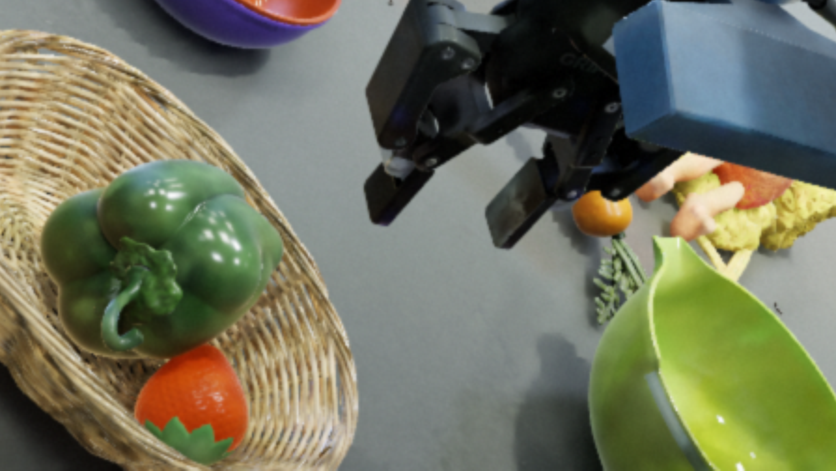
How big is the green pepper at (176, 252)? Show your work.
True size ≈ 8.7 cm
Opposite edges: (58, 307), (261, 214)
Apparent size = √((261 - 58)² + (307 - 214)²) = 223 px
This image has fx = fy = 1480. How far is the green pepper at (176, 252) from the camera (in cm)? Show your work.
Distance = focal length · true size / apparent size = 1480 · 8.7 / 223 = 57.7 cm
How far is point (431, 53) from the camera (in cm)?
50.9
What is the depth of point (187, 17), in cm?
79.2
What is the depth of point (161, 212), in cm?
57.8
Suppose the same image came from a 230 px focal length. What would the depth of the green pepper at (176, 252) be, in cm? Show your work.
Distance = focal length · true size / apparent size = 230 · 8.7 / 223 = 9.0 cm
